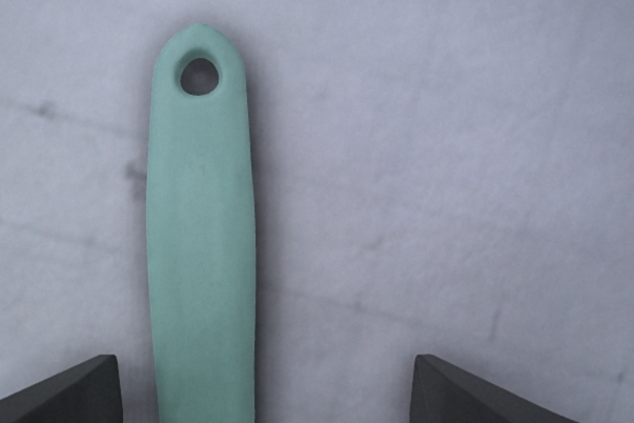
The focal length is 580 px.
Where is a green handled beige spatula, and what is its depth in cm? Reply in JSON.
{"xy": [215, 397], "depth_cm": 9.4}
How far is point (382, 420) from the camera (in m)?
0.104
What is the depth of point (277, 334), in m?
0.102
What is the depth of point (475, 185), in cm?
10.0
